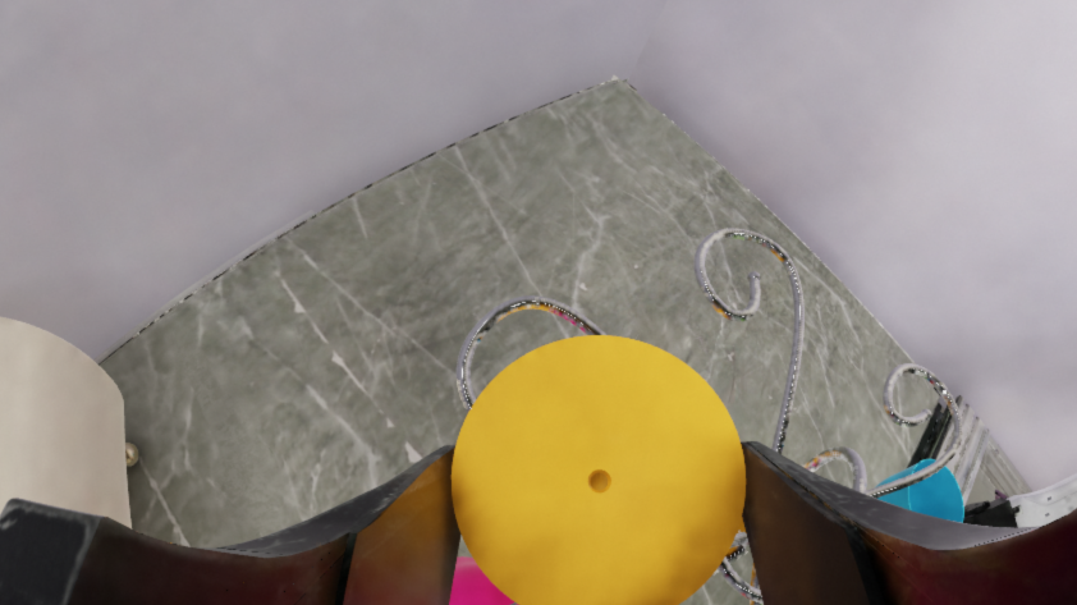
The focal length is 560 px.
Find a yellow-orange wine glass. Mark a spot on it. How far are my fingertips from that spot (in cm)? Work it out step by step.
Where the fingertips would meet: pixel (598, 444), depth: about 14.2 cm
Yellow-orange wine glass: pixel (636, 466), depth: about 14.2 cm
Forward = object depth - fingertip depth = 14.2 - 14.2 = 0.0 cm
Right of the fingertips: about 1.0 cm
Down from the fingertips: about 0.6 cm
Straight-line distance = sqrt(forward^2 + right^2 + down^2) = sqrt(0.0^2 + 1.0^2 + 0.6^2) = 1.2 cm
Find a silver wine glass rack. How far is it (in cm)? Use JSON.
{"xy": [800, 328], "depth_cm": 23.7}
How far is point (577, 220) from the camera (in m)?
0.659
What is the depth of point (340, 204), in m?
0.566
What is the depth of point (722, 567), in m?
0.189
